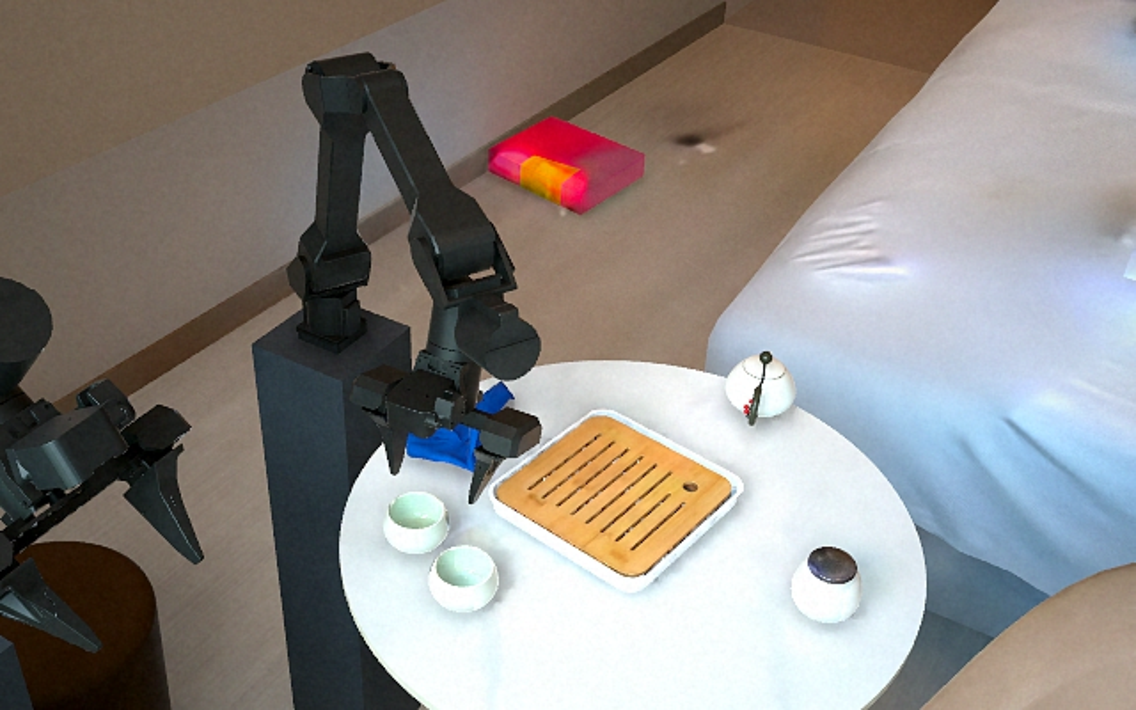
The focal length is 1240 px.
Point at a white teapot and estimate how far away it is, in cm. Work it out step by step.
Position in the image: (758, 400)
Edges: (731, 402), (789, 372)
Size in pixels = sqrt((789 - 731)**2 + (402 - 372)**2) = 65 px
Real size ~ 7.6 cm
Depth = focal length * real size / size in pixels = 1240 * 7.6 / 65 = 145.0 cm
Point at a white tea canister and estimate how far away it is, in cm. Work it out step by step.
Position in the image: (810, 600)
Edges: (791, 581), (859, 603)
Size in pixels = sqrt((859 - 791)**2 + (603 - 581)**2) = 71 px
Real size ~ 6.6 cm
Depth = focal length * real size / size in pixels = 1240 * 6.6 / 71 = 115.3 cm
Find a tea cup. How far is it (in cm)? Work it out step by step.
Position in the image: (405, 529)
Edges: (383, 522), (450, 522)
Size in pixels = 450 - 383 = 67 px
Real size ~ 6.6 cm
Depth = focal length * real size / size in pixels = 1240 * 6.6 / 67 = 122.1 cm
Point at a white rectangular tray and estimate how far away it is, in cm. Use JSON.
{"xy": [512, 517], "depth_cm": 128.3}
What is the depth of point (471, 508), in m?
1.311
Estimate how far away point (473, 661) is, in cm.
114.3
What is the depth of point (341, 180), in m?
1.358
